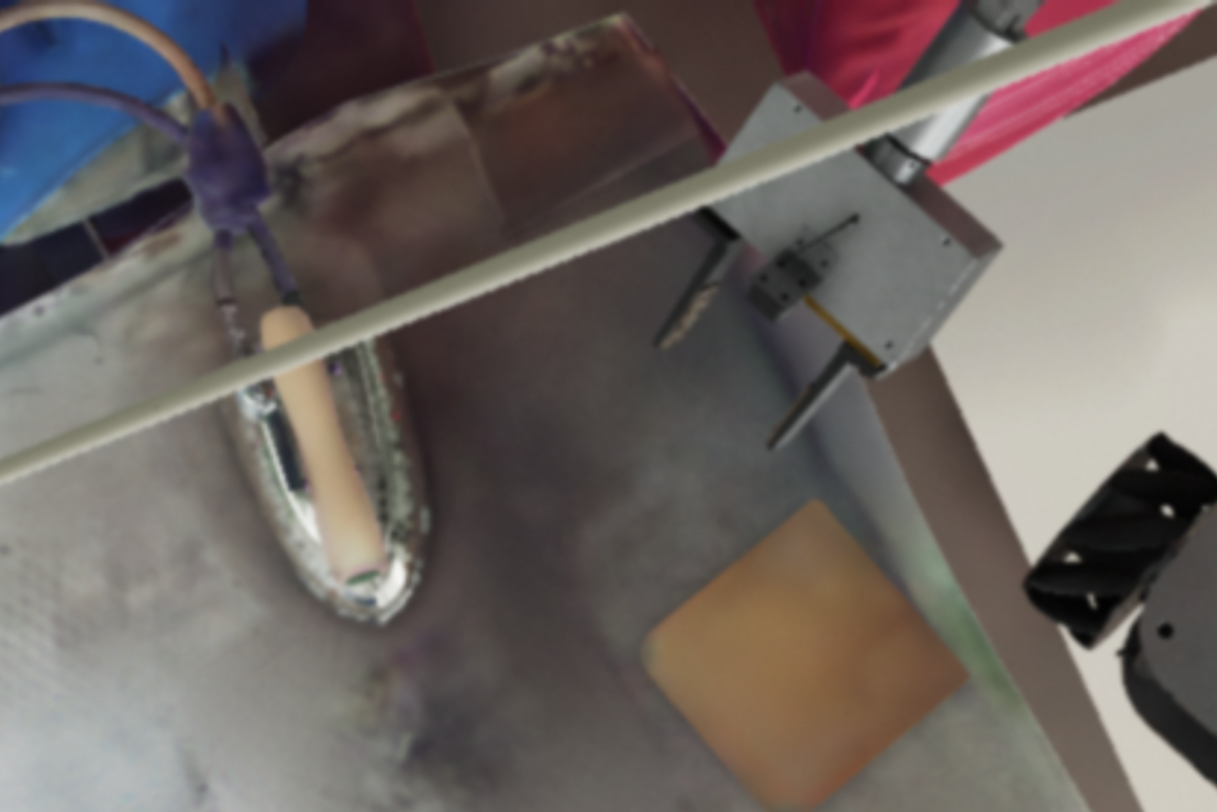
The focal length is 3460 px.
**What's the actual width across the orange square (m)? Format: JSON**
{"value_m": 0.16}

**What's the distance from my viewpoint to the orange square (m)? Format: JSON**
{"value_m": 2.20}

